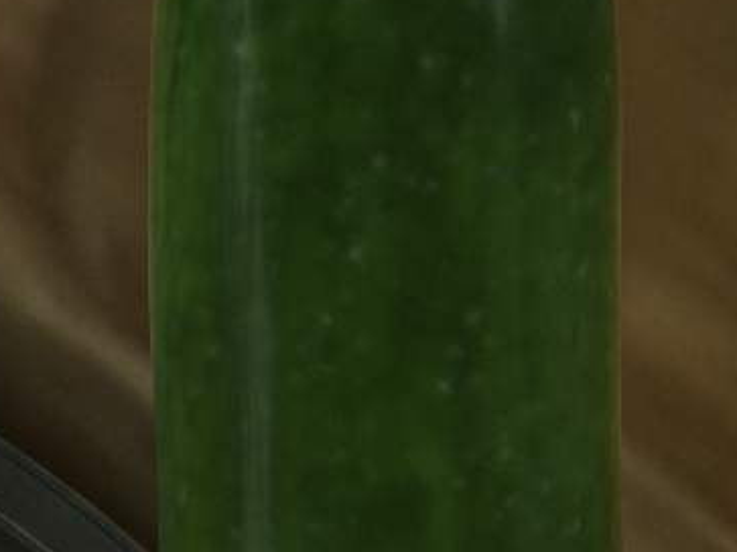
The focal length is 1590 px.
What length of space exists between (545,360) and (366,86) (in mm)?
27

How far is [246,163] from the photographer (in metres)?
0.128

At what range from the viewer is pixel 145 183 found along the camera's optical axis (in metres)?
0.218

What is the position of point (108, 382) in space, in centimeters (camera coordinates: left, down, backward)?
(3.5, 1.5, -22.1)

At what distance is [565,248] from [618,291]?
11 millimetres

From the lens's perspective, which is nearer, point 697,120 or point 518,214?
point 518,214

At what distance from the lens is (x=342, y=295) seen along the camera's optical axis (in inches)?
4.94

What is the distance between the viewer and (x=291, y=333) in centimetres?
12.7

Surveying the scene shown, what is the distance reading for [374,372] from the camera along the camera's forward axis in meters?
0.126

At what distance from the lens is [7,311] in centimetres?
22.1

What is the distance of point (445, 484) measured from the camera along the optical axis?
12.7cm

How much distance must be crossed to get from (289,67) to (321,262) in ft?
0.050

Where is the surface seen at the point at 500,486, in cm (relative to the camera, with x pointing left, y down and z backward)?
(-1.1, 1.7, -12.8)

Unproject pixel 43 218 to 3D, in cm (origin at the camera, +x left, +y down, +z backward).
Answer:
(4.4, -0.8, -21.9)

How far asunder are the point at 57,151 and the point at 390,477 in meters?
0.107

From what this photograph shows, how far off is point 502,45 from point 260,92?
0.064 feet

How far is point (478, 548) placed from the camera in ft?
0.420

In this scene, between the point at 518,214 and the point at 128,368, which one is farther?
the point at 128,368

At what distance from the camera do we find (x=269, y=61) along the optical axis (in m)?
0.127

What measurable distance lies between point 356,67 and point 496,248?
0.059ft
